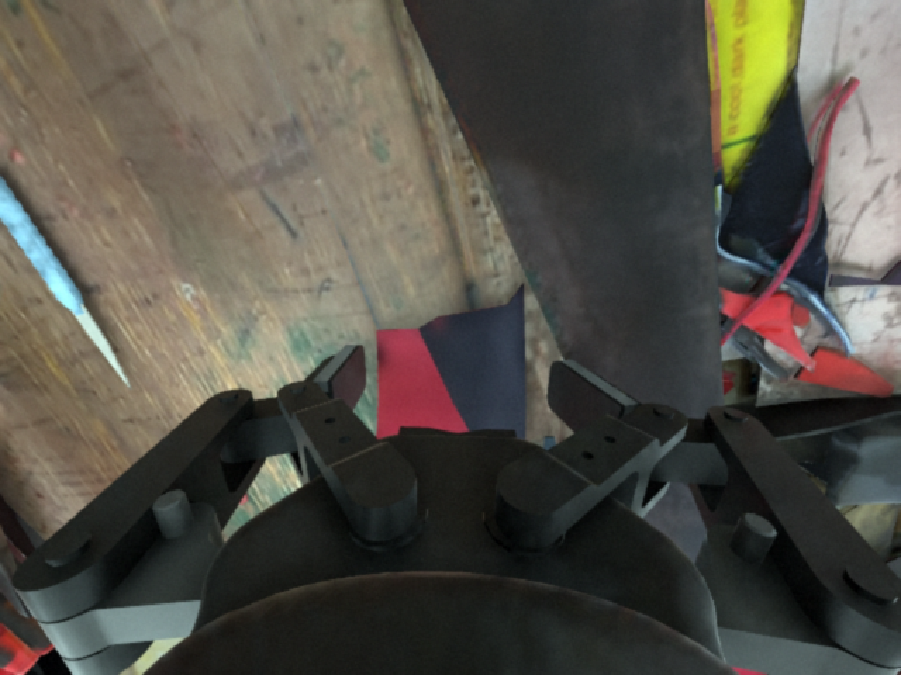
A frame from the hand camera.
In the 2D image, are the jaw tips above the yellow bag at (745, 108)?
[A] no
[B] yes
A
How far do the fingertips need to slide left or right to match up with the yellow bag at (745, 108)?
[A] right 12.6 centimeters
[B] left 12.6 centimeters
A
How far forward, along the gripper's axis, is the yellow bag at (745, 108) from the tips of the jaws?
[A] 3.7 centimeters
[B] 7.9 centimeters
A
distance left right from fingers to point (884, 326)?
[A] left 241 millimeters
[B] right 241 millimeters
B
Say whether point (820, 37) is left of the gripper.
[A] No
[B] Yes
A
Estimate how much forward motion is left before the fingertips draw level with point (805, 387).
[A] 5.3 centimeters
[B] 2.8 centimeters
A
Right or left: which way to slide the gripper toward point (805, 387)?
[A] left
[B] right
B
